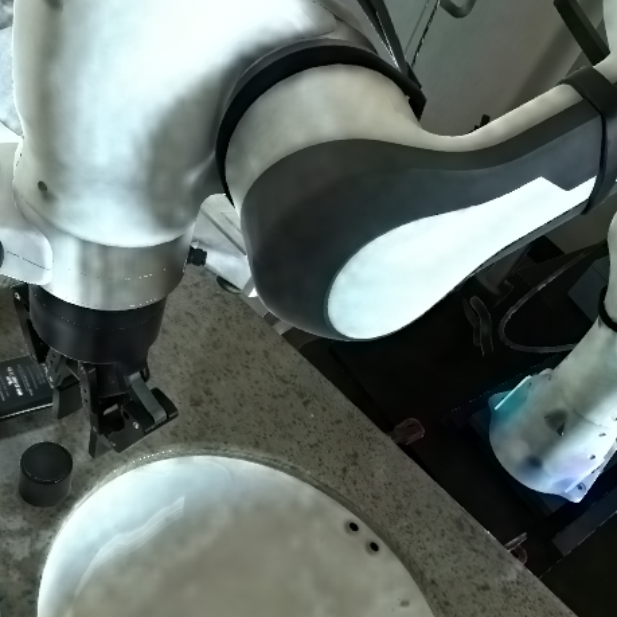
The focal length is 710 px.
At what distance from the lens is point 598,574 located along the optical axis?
901mm

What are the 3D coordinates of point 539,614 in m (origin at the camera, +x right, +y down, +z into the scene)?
(0.249, 0.329, 0.706)

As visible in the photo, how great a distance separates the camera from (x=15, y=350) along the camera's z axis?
733mm

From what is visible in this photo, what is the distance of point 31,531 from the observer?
0.614 m

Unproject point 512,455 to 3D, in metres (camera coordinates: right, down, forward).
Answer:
(0.272, 0.195, 0.907)

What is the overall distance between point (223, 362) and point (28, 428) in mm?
214

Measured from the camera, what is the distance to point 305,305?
30.8cm

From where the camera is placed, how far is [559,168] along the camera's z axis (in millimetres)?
311

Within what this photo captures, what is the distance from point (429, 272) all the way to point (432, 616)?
51.5cm

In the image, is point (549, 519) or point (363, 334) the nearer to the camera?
point (363, 334)

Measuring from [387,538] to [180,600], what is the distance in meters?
0.231

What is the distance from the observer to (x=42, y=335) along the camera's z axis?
42.5 cm

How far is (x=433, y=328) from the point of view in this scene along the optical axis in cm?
110.7

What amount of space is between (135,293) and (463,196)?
0.589 feet

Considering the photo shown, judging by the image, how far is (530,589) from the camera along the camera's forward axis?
2.376 ft

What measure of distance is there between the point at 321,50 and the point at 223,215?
0.508ft

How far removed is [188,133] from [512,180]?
5.46 inches

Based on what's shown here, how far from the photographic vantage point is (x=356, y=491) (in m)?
0.742

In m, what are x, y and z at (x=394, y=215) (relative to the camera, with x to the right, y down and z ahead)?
(0.035, -0.034, 0.288)
